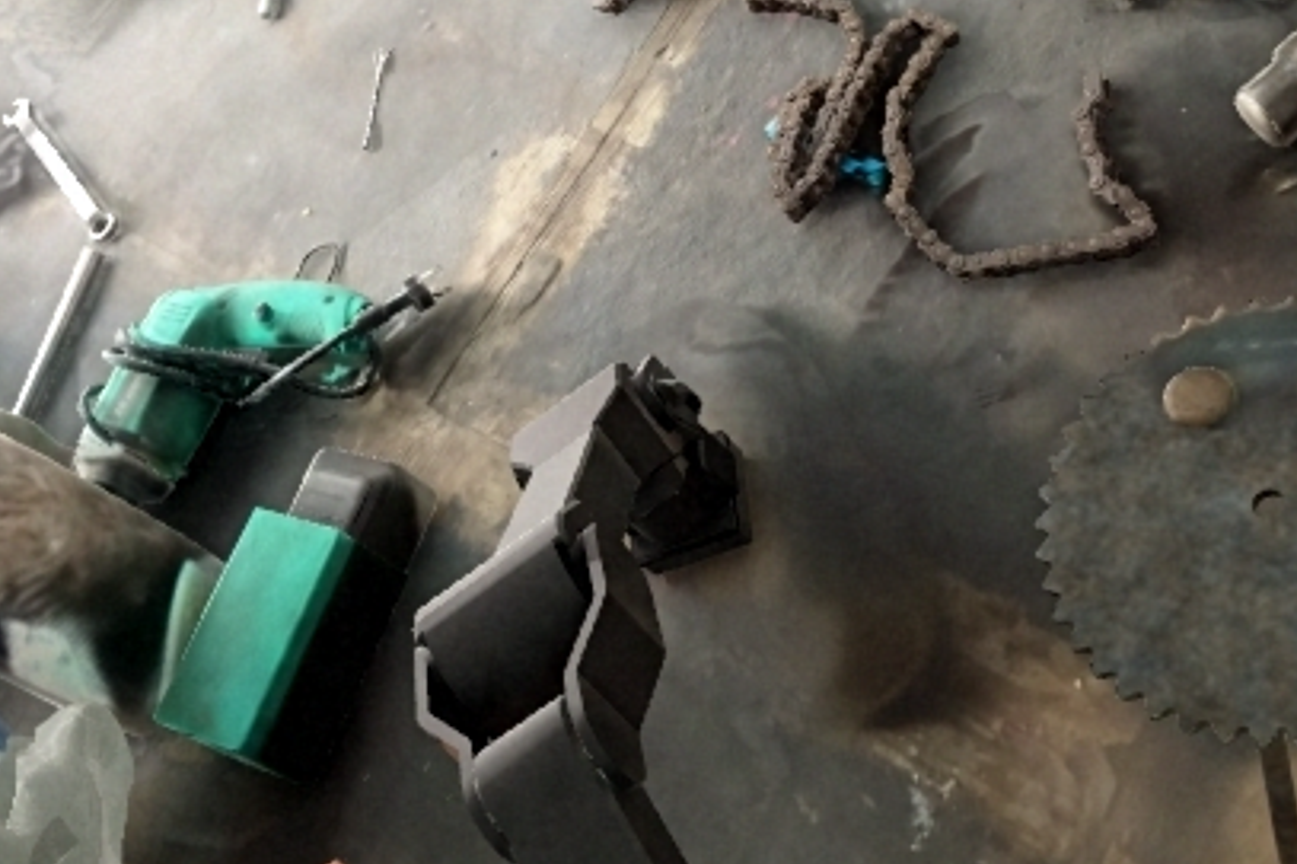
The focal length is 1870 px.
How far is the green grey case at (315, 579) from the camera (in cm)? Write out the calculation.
Physical size ≈ 19.3 cm
Edge pixels: (230, 758), (374, 456)
Apparent size = √((374 − 230)² + (758 − 456)²) = 335 px
Depth = focal length × physical size / apparent size = 1870 × 19.3 / 335 = 107.7 cm
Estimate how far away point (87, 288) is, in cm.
144.4
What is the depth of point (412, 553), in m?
1.130
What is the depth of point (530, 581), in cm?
65.8
